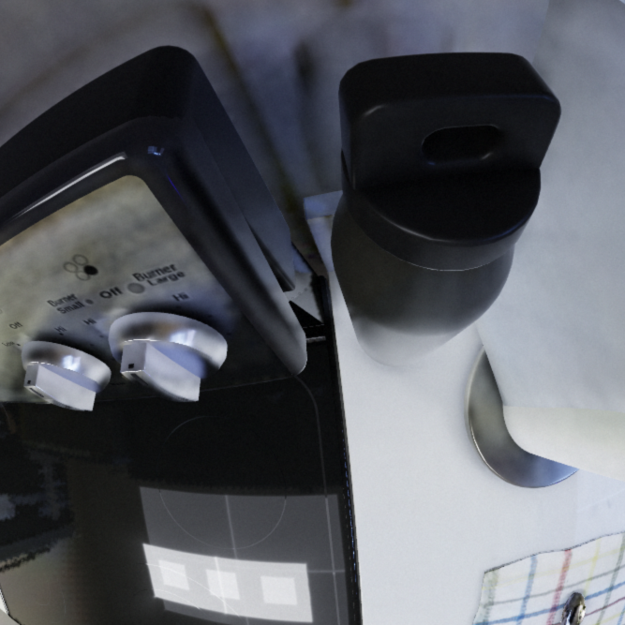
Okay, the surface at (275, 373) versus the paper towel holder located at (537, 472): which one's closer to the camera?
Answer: surface at (275, 373)
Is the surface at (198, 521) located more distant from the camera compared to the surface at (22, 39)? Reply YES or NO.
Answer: YES.
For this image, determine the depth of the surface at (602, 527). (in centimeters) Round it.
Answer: 22
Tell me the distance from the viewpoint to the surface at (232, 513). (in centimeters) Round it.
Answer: 30
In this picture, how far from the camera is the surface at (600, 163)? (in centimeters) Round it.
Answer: 8
